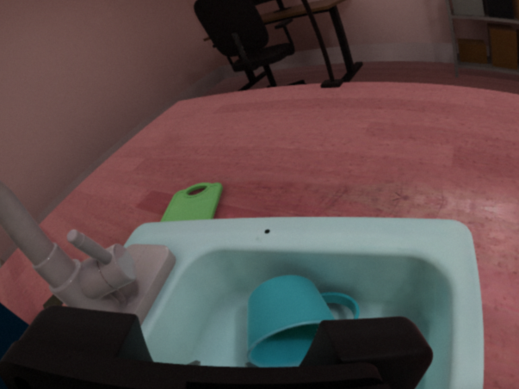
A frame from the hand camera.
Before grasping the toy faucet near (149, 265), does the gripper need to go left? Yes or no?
yes

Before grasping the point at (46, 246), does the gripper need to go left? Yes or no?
yes

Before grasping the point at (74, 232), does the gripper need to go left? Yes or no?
yes

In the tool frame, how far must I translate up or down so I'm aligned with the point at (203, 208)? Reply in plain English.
The up/down offset of the point at (203, 208) from the tool axis, in the tool frame, is 0.7 inches down.

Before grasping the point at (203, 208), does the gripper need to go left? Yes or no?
yes

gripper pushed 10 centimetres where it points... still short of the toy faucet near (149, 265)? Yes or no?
no

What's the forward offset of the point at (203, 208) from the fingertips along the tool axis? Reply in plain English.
The approach-axis offset between the TCP and the point at (203, 208) is 11.5 inches.

